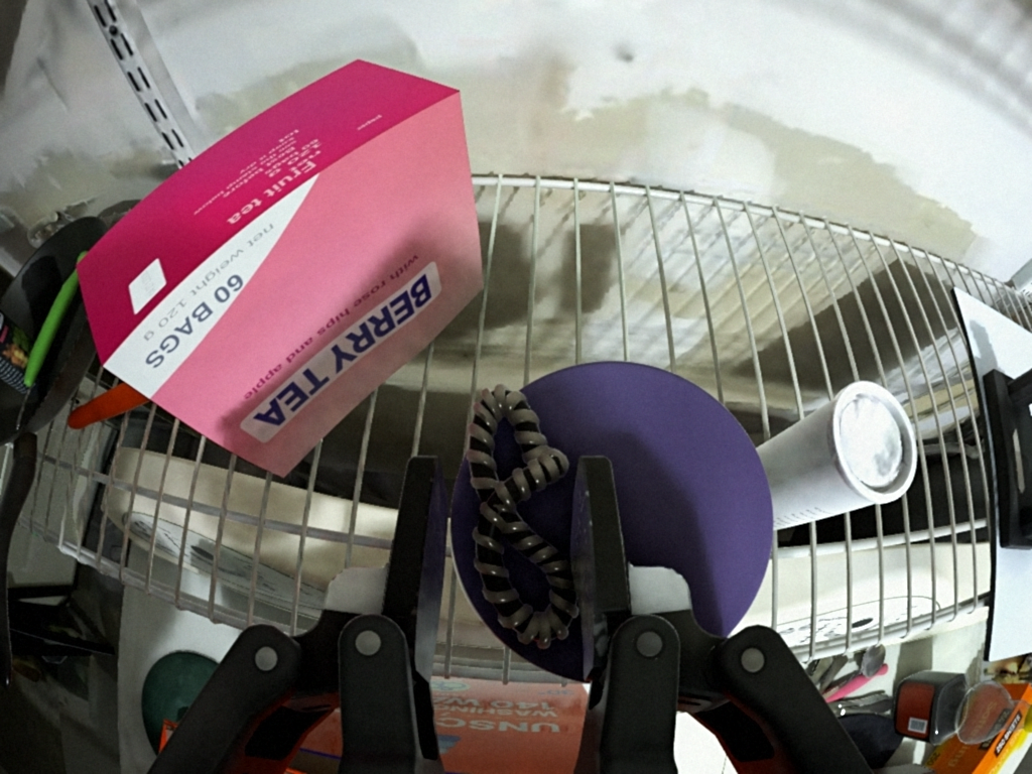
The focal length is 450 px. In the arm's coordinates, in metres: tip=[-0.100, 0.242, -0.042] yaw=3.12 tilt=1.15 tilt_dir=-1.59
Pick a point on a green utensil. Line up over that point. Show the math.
Green utensil: at (57, 311)
Where the gripper would land: (510, 485)
Gap right in the picture ≈ -0.348 m
Gap up in the picture ≈ 0.115 m
Picture right, in the arm's axes = (cos(yaw), sin(yaw)) = (cos(3.12), sin(3.12)) = (-1.000, 0.022)
Picture up, in the arm's axes = (-sin(yaw), cos(yaw)) = (-0.022, -1.000)
Move = gap right × picture right + gap up × picture up = -0.348 × (-1.000, 0.022) + 0.115 × (-0.022, -1.000) = (0.345, -0.123) m
New position = tip + move = (-0.100, 0.242) + (0.345, -0.123) = (0.245, 0.119) m
Length of the move = √(0.345² + (-0.123)²) = 0.366 m
Already lined up (within 0.02 m)? 0.366 ≥ 0.02, so no
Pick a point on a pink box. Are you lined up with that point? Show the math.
Pink box: at (329, 276)
Where the gripper would land: (510, 485)
Gap right in the picture ≈ -0.062 m
Gap up in the picture ≈ 0.069 m
Picture right, in the arm's axes = (cos(yaw), sin(yaw)) = (cos(3.12), sin(3.12)) = (-1.000, 0.022)
Picture up, in the arm's axes = (-sin(yaw), cos(yaw)) = (-0.022, -1.000)
Move = gap right × picture right + gap up × picture up = -0.062 × (-1.000, 0.022) + 0.069 × (-0.022, -1.000) = (0.060, -0.070) m
New position = tip + move = (-0.100, 0.242) + (0.060, -0.070) = (-0.040, 0.172) m
Length of the move = √(0.060² + (-0.070)²) = 0.092 m
Lined up (within 0.02 m)? 0.092 ≥ 0.02, so no
